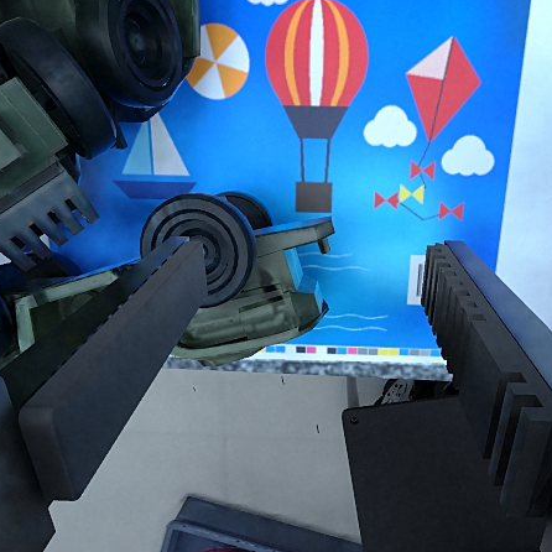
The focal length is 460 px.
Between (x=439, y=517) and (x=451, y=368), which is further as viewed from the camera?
(x=439, y=517)

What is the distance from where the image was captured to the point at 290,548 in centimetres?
102.3

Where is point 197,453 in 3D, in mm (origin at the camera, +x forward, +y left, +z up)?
(1101, 186, -429)

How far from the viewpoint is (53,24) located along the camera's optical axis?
0.187 m

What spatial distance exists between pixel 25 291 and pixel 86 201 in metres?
0.073

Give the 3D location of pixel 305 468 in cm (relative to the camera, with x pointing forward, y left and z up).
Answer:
(107.4, -7.1, -46.3)

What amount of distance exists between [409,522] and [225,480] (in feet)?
1.755

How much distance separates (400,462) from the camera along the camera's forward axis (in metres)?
0.684

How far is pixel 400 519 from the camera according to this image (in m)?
0.703

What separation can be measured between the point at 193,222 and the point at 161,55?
2.73 inches

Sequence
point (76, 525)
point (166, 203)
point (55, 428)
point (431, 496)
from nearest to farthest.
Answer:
point (55, 428) < point (166, 203) < point (431, 496) < point (76, 525)

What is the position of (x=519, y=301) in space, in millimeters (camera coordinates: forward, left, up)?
(61, -34, -4)

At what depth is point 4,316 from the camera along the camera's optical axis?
206 millimetres

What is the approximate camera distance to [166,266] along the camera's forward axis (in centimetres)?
8.0

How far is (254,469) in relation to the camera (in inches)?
42.96

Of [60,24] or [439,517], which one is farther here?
[439,517]

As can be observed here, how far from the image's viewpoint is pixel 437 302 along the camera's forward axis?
0.076 m

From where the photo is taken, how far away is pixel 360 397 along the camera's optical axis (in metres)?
1.021

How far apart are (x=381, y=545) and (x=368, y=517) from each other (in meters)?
0.058

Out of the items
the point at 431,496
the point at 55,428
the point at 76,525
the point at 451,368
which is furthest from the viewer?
the point at 76,525

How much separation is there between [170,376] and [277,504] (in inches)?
16.24

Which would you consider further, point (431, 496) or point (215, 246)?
point (431, 496)

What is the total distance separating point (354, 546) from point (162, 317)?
4.031 ft
